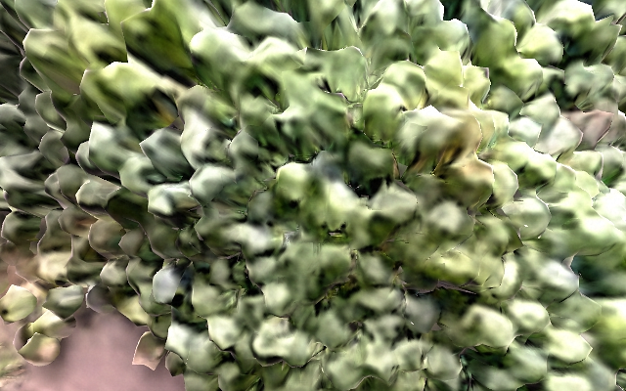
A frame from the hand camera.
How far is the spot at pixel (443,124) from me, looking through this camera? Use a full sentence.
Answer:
The camera is separated from the spot at pixel (443,124) by 91 millimetres.
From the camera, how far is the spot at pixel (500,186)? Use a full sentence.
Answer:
The spot at pixel (500,186) is at a depth of 103 millimetres.
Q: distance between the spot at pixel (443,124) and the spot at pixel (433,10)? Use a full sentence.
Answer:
The estimated distance from the spot at pixel (433,10) to the spot at pixel (443,124) is 39 millimetres.
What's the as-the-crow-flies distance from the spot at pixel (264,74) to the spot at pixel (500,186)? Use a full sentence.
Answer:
The vector from the spot at pixel (264,74) to the spot at pixel (500,186) has a length of 76 millimetres.
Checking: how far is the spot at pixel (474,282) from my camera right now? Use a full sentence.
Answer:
Judging by eye, the spot at pixel (474,282) is 106 millimetres from the camera.
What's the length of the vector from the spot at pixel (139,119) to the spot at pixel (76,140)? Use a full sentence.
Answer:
The estimated distance from the spot at pixel (76,140) to the spot at pixel (139,119) is 29 millimetres.
